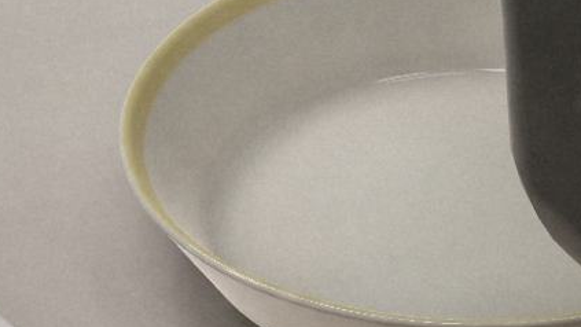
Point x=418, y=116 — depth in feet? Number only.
4.7
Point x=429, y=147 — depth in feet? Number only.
4.7
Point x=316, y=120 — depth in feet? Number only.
4.7
